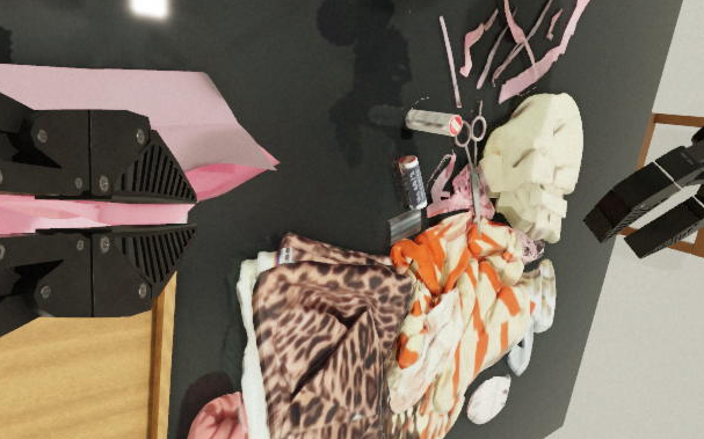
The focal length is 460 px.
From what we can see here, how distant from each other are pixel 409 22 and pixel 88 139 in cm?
38.9

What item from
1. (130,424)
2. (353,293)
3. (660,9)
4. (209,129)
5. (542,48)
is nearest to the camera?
(209,129)

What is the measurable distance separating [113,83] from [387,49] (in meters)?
0.262

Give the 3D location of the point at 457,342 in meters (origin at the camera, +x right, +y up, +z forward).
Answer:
(0.131, -0.153, 0.569)

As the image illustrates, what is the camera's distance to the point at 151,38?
0.319 meters

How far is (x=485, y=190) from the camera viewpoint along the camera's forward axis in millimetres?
590

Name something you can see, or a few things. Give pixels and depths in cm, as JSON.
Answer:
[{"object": "cream cloth", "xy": [546, 145], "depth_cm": 63.7}, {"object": "wooden tray", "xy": [168, 314], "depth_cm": 35.3}, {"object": "silver scissors", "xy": [476, 197], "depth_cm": 57.0}, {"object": "leopard print fabric", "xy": [342, 315], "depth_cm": 45.8}]

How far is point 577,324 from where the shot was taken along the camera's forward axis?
0.907 metres

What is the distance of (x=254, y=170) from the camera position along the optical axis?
0.239m

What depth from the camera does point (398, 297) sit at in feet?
1.635

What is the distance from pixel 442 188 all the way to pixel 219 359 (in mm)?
309

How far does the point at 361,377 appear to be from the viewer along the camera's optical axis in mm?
484

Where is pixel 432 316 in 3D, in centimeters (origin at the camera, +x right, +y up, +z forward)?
(9.0, -11.0, 51.6)

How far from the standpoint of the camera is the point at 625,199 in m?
0.381

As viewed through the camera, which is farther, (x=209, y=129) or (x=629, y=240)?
(x=629, y=240)

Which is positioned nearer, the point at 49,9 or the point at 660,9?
the point at 49,9

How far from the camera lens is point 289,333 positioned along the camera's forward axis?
0.421 metres

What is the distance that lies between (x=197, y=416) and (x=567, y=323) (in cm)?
72.6
